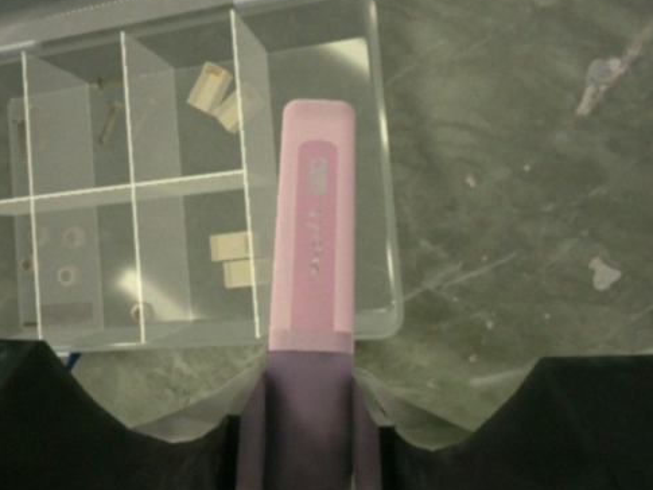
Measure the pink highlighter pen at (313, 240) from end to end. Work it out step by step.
Actual span ≈ 7.8 cm
Edge pixels: (310, 352), (319, 99)
Span in pixels = √((319 − 310)² + (352 − 99)²) = 253 px
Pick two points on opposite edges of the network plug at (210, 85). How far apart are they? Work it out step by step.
Actual span ≈ 2.1 cm
Edge pixels: (200, 108), (220, 67)
Span in pixels = √((220 − 200)² + (108 − 67)²) = 46 px
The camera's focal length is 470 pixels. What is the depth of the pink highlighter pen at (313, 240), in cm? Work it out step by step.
Depth = focal length × actual span ÷ span in pixels = 470 × 7.8 ÷ 253 = 14.5 cm
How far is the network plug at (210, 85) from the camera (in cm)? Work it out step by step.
Depth = focal length × actual span ÷ span in pixels = 470 × 2.1 ÷ 46 = 21.5 cm
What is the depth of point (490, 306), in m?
0.200
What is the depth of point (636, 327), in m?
0.188
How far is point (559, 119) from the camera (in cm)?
19.6
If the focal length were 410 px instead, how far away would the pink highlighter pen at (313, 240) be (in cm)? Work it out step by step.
Depth = focal length × actual span ÷ span in pixels = 410 × 7.8 ÷ 253 = 12.6 cm
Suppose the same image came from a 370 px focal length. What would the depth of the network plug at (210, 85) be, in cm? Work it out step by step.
Depth = focal length × actual span ÷ span in pixels = 370 × 2.1 ÷ 46 = 16.9 cm
